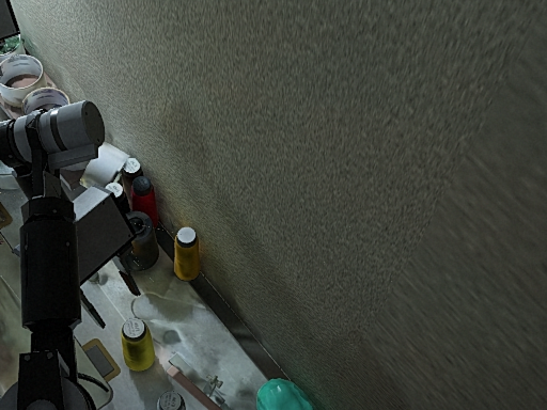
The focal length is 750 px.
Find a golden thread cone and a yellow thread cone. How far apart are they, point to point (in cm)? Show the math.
Golden thread cone: pixel (184, 241), depth ~ 118.5 cm
Yellow thread cone: pixel (140, 344), depth ~ 111.2 cm
Difference across the image ~ 15.8 cm
Depth difference = 118.5 - 111.2 = 7.3 cm
Straight-line distance = sqrt(difference across the image**2 + depth difference**2) = sqrt(15.8**2 + 7.3**2) = 17.4 cm
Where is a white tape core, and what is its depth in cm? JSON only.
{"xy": [12, 95], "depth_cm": 133.4}
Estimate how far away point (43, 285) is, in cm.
79.7
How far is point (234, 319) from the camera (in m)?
1.26
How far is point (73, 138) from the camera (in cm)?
85.4
